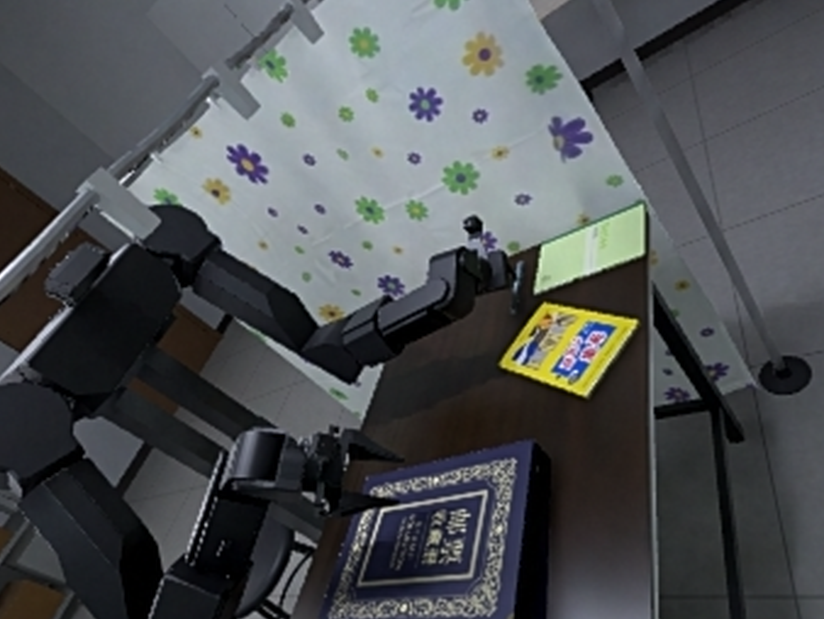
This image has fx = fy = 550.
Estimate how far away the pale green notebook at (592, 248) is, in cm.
100.9
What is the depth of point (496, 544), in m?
0.668
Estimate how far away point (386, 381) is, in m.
1.188
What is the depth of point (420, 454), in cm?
96.2
